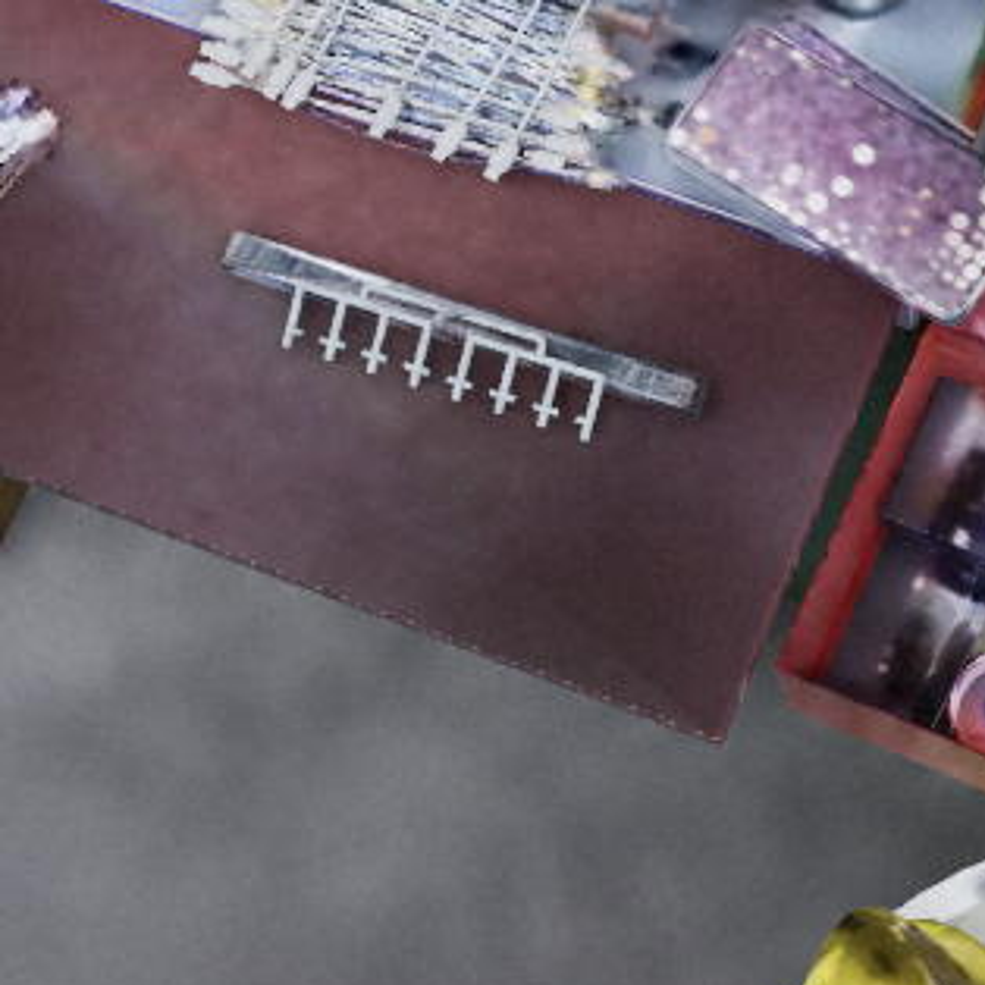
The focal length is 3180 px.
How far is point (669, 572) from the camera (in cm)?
144.1
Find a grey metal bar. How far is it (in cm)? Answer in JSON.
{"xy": [274, 258], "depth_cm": 147.9}
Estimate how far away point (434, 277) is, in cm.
148.4
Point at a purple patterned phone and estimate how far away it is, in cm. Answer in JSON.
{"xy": [955, 236], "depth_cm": 146.0}
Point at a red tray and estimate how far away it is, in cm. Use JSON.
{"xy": [879, 578], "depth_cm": 155.4}
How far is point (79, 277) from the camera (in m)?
1.496
